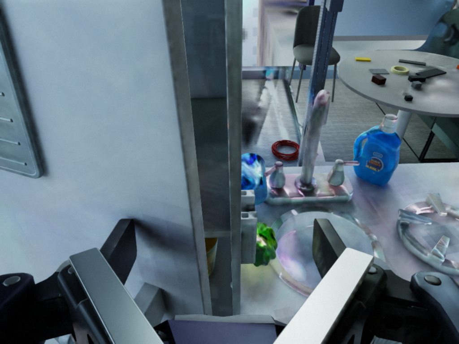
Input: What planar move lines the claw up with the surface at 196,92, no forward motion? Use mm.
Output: 49 mm to the left / 27 mm up
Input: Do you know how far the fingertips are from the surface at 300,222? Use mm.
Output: 388 mm
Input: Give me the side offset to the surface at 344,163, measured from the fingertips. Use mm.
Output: 189 mm to the right
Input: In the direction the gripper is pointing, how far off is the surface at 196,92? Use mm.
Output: 364 mm
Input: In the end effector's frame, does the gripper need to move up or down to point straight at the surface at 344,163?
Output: down
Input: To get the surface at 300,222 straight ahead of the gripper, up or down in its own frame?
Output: down
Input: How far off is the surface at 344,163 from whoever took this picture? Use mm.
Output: 529 mm
